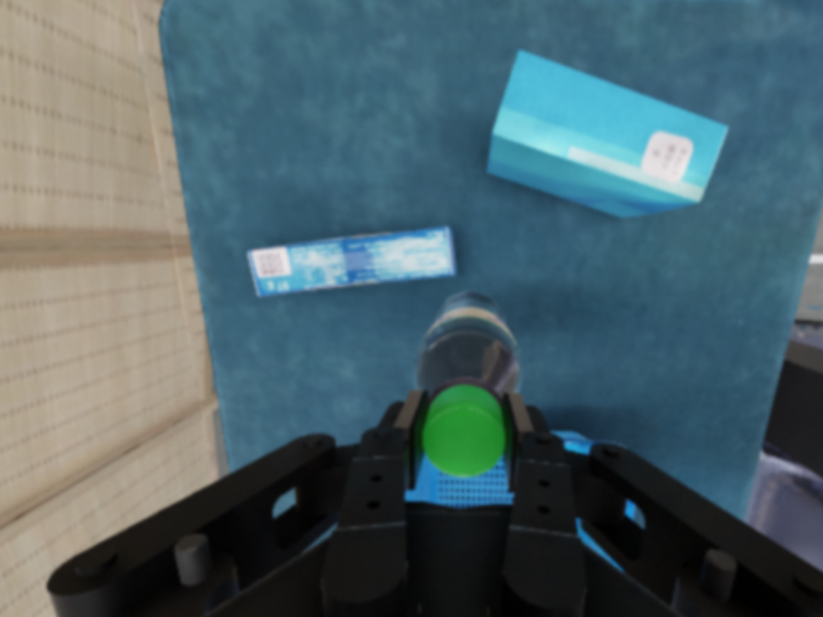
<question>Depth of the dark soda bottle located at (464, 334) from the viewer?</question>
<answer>Roughly 19.7 centimeters</answer>
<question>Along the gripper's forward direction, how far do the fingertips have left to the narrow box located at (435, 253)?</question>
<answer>Roughly 28.5 centimeters</answer>
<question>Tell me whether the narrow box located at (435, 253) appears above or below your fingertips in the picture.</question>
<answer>Above</answer>
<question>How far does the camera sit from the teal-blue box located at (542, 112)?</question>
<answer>Roughly 27.1 centimeters</answer>
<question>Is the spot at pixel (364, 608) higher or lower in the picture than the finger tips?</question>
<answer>Lower</answer>
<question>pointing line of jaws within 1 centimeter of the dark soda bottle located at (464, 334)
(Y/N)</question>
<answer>N</answer>
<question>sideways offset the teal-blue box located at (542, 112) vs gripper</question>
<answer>5.1 centimeters to the right</answer>
